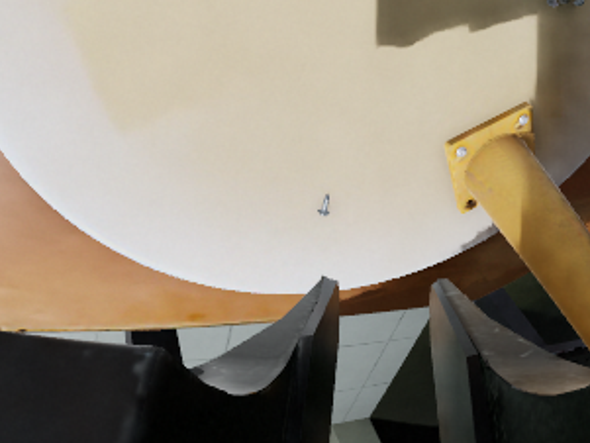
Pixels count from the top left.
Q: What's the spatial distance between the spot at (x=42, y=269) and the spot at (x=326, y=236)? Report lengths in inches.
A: ~6.8 inches
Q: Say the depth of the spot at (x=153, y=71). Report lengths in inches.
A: ~8.1 inches
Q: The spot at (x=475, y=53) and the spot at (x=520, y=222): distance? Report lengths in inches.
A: ~3.8 inches
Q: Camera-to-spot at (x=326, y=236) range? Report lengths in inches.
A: ~11.7 inches
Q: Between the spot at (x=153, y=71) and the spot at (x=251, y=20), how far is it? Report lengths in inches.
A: ~1.9 inches
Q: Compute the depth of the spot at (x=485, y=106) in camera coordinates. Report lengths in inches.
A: ~10.6 inches
